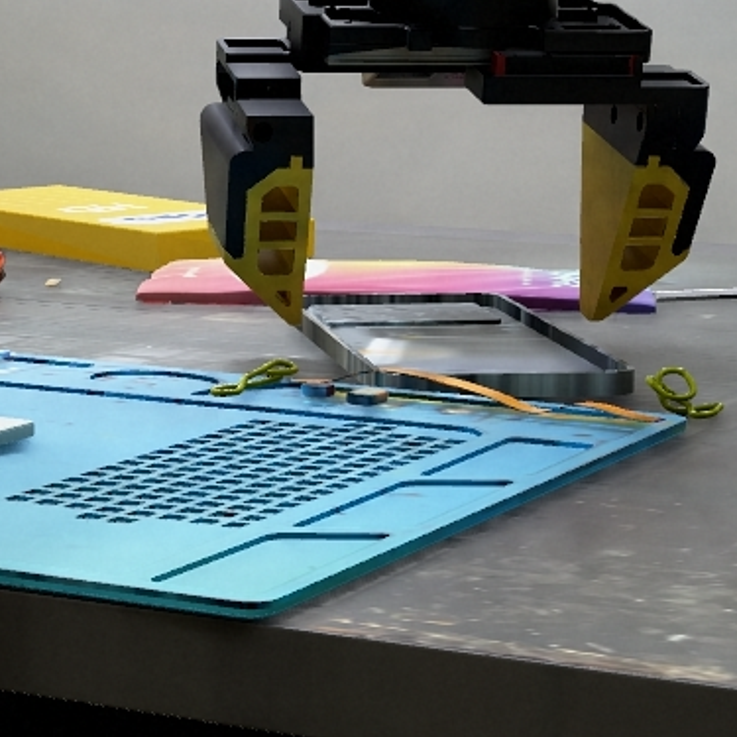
[INFO] the orange flex cable located at (468, 386) camera distance: 0.755 m
[INFO] closest between pixel (154, 14) and pixel (276, 698): Pixel (276, 698)
[INFO] camera-to-pixel (671, 311) distance: 0.973 m
